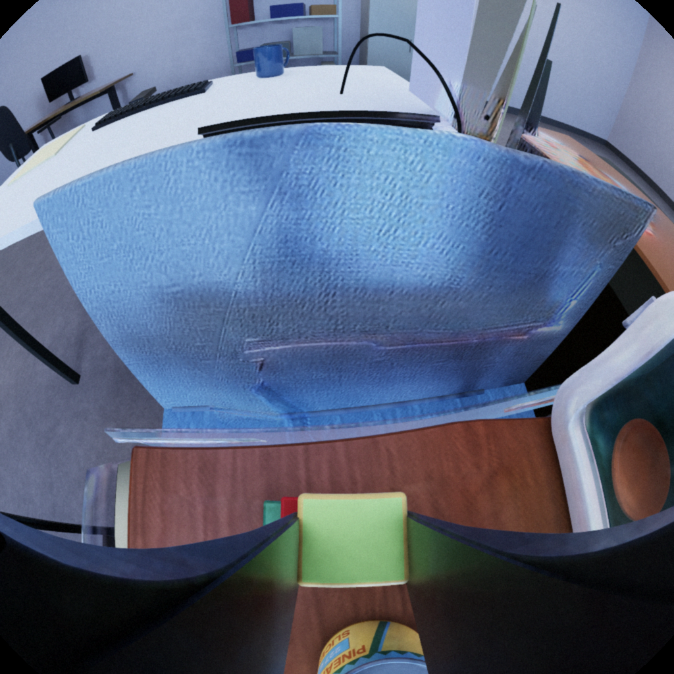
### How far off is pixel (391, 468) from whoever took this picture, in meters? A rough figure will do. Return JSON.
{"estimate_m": 0.17}

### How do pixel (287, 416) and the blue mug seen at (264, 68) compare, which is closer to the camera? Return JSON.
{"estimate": "pixel (287, 416)"}

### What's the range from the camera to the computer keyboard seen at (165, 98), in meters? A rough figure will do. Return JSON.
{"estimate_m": 0.56}

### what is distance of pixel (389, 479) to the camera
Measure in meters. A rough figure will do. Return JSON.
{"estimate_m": 0.17}

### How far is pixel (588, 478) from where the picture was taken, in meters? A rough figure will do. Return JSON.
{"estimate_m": 0.13}

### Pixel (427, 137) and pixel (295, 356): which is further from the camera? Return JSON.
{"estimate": "pixel (295, 356)"}

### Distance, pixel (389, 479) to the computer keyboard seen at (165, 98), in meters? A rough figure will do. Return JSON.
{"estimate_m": 0.95}

